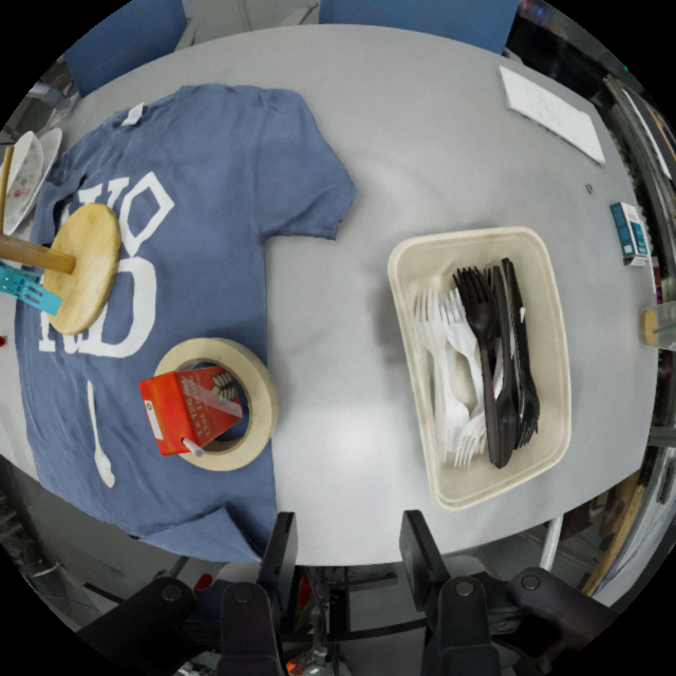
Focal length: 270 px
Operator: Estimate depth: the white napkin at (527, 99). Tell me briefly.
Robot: Looking through the camera, the white napkin at (527, 99) is about 22.5 centimetres away.
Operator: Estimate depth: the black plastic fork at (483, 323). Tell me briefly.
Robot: Looking through the camera, the black plastic fork at (483, 323) is about 20.0 centimetres away.
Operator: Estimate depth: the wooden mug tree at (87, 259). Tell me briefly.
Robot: Looking through the camera, the wooden mug tree at (87, 259) is about 20.4 centimetres away.
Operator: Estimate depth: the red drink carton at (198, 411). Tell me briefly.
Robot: Looking through the camera, the red drink carton at (198, 411) is about 14.9 centimetres away.
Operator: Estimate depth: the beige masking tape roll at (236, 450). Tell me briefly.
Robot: Looking through the camera, the beige masking tape roll at (236, 450) is about 19.6 centimetres away.
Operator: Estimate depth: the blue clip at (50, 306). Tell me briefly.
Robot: Looking through the camera, the blue clip at (50, 306) is about 17.2 centimetres away.
